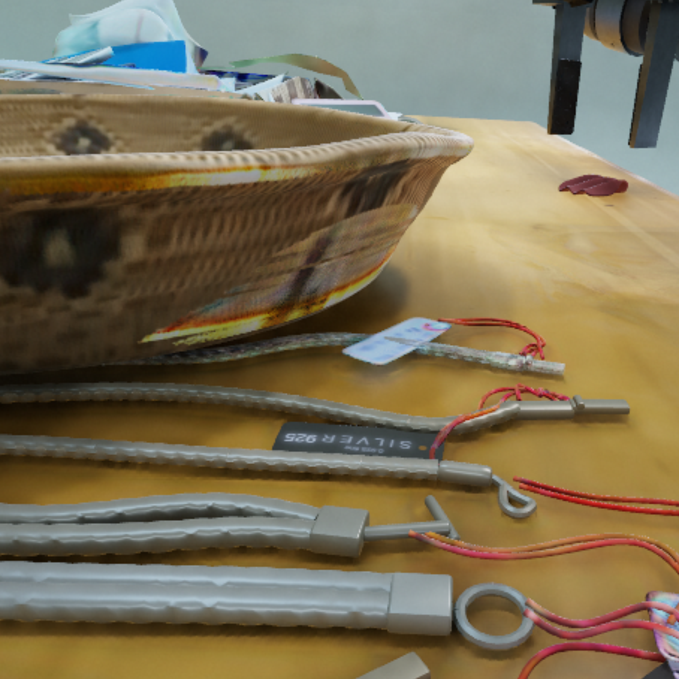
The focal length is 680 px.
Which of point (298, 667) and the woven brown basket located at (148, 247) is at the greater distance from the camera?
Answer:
woven brown basket located at (148, 247)
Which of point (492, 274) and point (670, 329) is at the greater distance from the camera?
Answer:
point (492, 274)
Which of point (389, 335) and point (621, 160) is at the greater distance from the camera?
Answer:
point (621, 160)
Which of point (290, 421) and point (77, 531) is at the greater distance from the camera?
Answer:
point (290, 421)
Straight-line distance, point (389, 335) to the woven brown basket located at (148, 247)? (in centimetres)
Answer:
7.7
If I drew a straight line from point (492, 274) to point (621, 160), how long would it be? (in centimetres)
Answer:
108.8
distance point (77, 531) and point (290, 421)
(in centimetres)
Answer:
5.7
